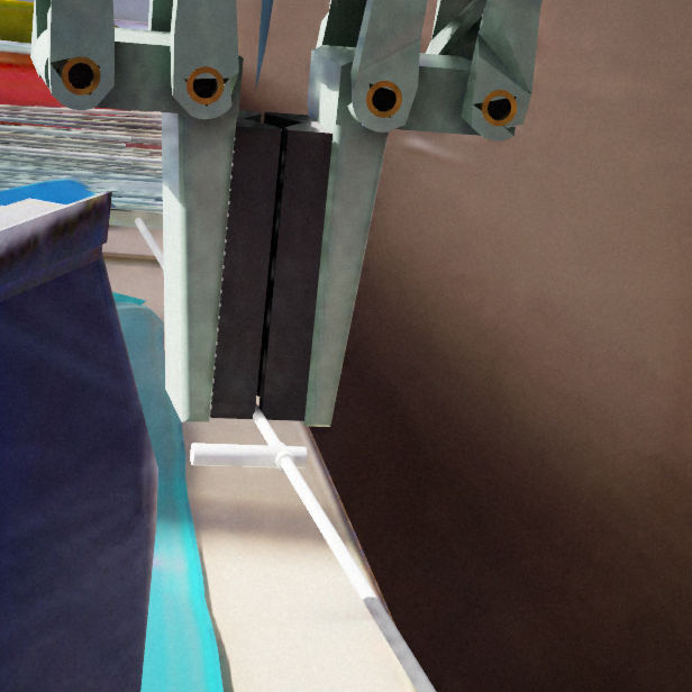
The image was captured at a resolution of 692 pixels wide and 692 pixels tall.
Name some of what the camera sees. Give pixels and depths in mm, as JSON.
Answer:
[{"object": "thin white stick", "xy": [207, 452], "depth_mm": 309}]

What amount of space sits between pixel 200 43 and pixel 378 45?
0.094ft

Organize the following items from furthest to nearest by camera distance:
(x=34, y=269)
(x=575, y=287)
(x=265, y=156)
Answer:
(x=575, y=287) > (x=265, y=156) > (x=34, y=269)

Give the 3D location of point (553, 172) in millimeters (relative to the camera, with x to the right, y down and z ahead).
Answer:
(97, -81, 925)

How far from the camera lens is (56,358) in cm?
22.4

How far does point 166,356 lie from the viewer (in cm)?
34.7

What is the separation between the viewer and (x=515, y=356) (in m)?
0.945

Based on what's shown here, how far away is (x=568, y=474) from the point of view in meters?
0.943

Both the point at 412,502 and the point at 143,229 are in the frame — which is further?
the point at 412,502

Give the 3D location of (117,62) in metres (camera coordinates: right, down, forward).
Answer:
(-0.036, -0.045, 0.313)

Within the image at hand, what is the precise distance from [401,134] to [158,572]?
1.926 ft

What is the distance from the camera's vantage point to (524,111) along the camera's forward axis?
32.6cm

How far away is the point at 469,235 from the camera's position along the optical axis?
3.102 ft

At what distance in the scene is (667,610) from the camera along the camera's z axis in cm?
93.5

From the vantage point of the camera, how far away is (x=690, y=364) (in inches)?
35.91

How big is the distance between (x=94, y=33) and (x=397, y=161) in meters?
0.652

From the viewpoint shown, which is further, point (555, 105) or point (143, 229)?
point (555, 105)
